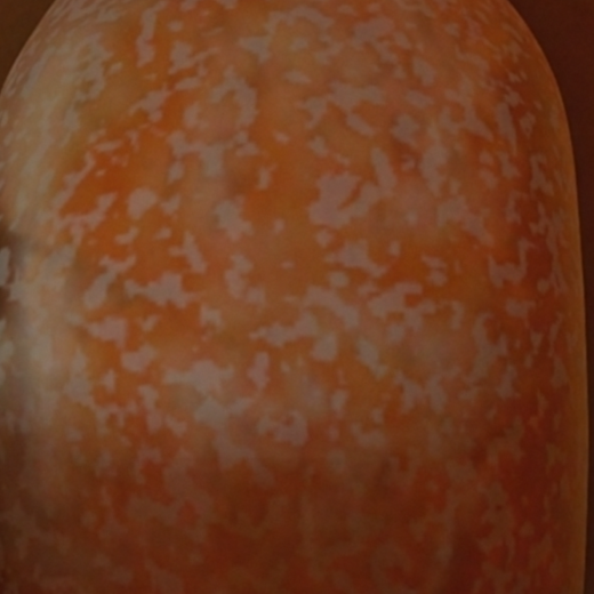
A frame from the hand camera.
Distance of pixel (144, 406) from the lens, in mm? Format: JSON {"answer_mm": 70}
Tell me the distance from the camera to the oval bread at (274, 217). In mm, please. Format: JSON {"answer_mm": 71}
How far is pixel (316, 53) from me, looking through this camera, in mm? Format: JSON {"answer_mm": 76}
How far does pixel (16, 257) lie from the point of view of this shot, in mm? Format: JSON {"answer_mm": 76}
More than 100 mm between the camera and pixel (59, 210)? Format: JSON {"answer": false}
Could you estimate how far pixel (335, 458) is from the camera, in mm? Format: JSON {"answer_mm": 70}
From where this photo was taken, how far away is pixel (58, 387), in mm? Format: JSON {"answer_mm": 73}
